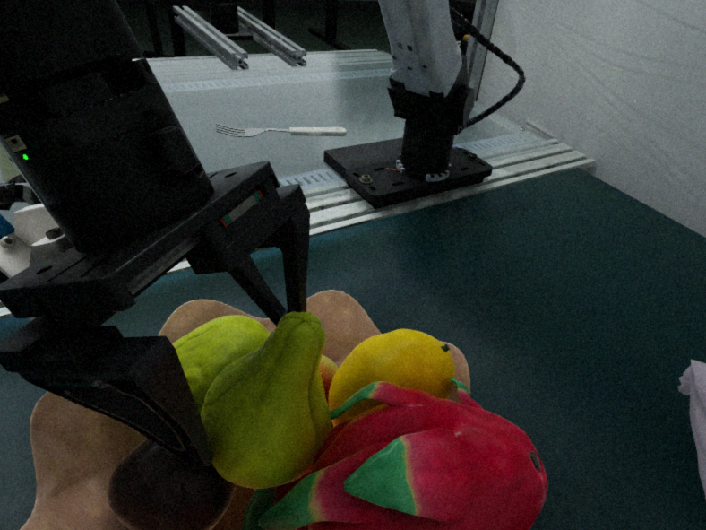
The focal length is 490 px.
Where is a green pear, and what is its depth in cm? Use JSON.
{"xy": [273, 400], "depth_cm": 21.8}
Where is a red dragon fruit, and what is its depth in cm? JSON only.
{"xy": [446, 472], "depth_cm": 19.5}
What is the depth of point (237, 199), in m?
0.206
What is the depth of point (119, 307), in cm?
15.8
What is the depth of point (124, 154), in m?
0.168
